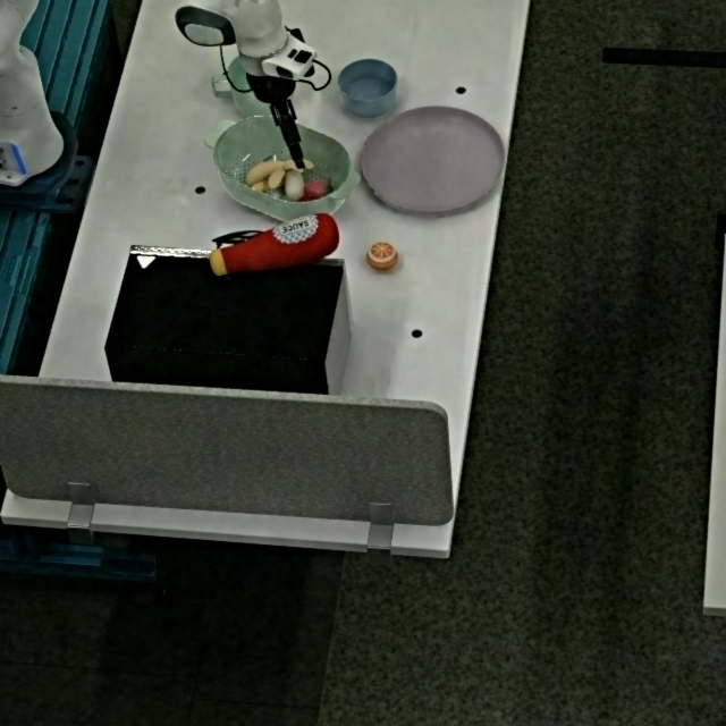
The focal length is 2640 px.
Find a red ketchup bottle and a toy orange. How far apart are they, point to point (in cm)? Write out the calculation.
Red ketchup bottle: at (303, 238), depth ≈ 445.8 cm
Toy orange: at (374, 254), depth ≈ 473.7 cm
Difference across the image ≈ 12.3 cm
Depth difference = 473.7 - 445.8 = 27.9 cm
Distance = sqrt(difference across the image^2 + depth difference^2) = sqrt(12.3^2 + 27.9^2) = 30.5 cm
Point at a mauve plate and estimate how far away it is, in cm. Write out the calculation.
Pixel: (421, 152)
Edge pixels: (360, 160), (505, 160)
Apparent size = 505 - 360 = 145 px
True size ≈ 26.9 cm
Distance from the camera = focal length * true size / apparent size = 2640 * 26.9 / 145 = 489.8 cm
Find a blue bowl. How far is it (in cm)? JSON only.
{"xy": [378, 79], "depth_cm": 505.7}
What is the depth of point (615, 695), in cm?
484.3
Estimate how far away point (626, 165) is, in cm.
567.7
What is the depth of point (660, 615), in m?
4.947
